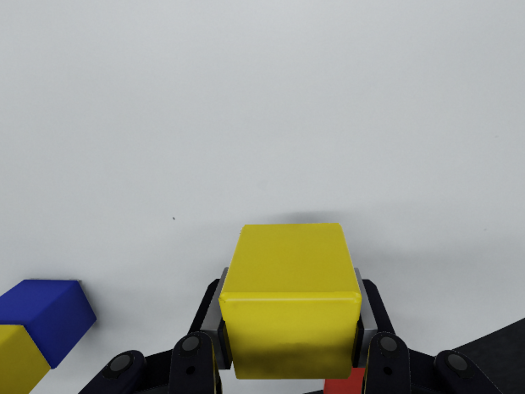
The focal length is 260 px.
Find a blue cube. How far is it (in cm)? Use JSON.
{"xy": [52, 318], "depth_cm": 20.4}
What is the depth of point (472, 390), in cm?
7.1
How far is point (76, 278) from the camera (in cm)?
22.8
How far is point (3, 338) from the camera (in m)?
0.17
